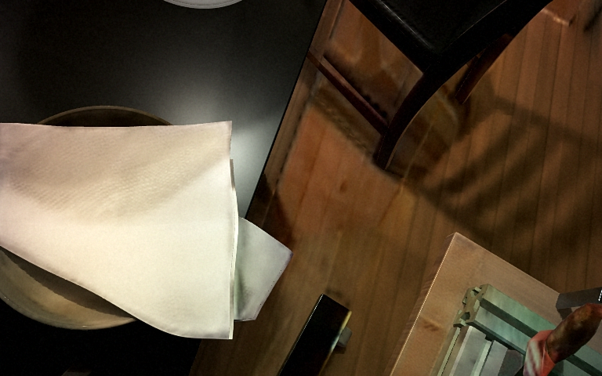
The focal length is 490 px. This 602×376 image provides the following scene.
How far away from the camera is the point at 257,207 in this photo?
48.12 inches

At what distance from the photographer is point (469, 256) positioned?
0.473 m

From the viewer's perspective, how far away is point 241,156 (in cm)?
44.8

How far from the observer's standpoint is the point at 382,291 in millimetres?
1215

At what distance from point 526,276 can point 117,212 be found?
382mm

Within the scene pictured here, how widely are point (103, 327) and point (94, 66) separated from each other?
24.6 cm

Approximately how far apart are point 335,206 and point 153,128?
0.913 meters

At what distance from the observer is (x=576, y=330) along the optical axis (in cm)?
36.5

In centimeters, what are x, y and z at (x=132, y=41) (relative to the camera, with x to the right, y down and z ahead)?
(-16.0, -13.9, 46.3)

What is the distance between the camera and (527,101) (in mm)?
1493

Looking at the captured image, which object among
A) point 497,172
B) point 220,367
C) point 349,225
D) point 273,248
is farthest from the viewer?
point 497,172

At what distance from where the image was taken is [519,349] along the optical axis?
413mm

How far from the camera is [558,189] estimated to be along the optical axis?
4.635 feet

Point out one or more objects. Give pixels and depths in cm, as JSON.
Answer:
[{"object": "black chair", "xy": [474, 27], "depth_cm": 81.8}, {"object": "white napkin", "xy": [190, 254], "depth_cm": 34.4}]

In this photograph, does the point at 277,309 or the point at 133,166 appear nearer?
the point at 133,166

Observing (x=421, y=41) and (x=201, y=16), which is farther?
(x=421, y=41)

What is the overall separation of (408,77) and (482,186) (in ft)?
1.246

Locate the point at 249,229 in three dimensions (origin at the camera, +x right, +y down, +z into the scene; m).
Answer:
(-0.038, 0.030, 0.358)
